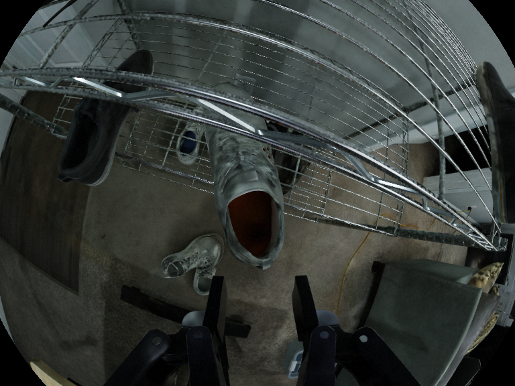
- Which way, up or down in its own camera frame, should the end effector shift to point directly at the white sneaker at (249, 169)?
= up
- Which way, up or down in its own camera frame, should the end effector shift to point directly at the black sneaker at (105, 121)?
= up
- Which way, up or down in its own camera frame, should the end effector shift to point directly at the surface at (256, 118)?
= up
